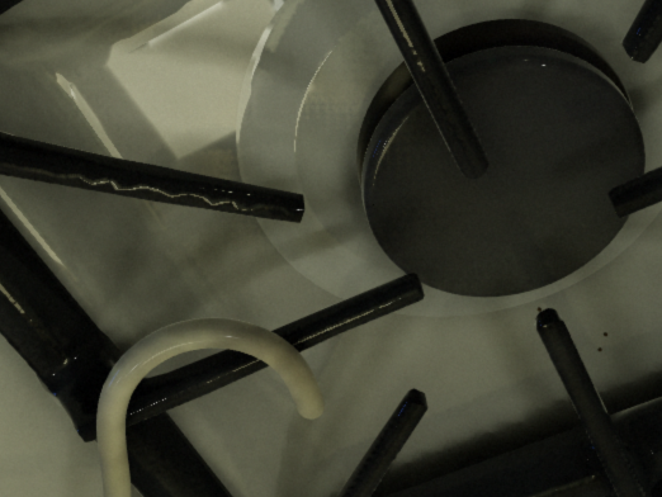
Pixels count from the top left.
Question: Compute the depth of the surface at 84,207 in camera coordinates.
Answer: 10.9 in

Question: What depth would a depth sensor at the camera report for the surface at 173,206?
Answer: 11.3 in

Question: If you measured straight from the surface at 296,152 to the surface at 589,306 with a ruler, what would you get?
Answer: 3.9 in

